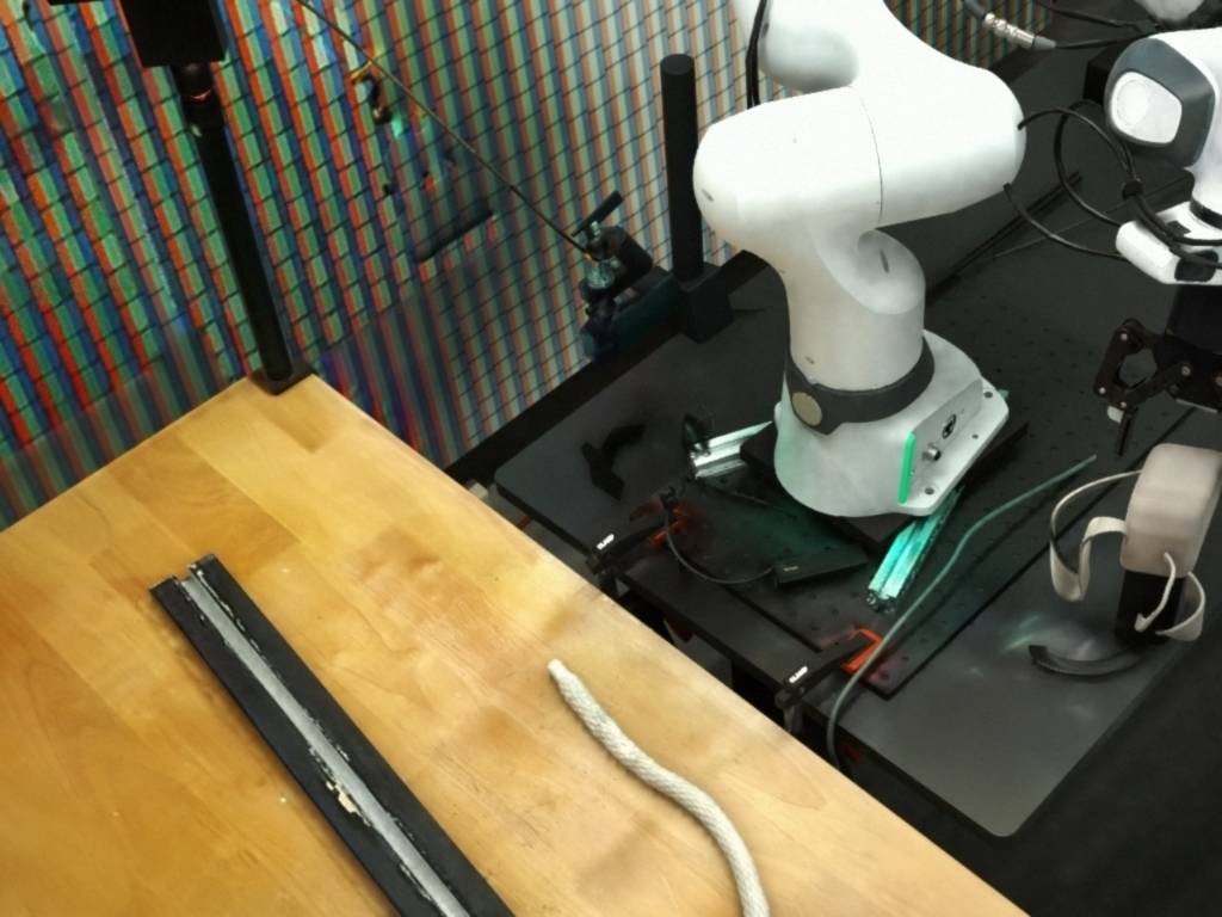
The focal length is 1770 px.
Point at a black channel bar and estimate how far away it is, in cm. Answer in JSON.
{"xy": [248, 662], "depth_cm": 154.7}
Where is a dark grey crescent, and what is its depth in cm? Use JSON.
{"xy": [1104, 670], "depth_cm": 145.0}
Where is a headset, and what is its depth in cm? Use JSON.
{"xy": [1156, 605], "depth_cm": 143.2}
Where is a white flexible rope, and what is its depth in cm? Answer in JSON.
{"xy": [693, 798], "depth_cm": 140.1}
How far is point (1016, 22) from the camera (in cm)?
308.4
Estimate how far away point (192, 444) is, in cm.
174.7
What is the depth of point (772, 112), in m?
1.31
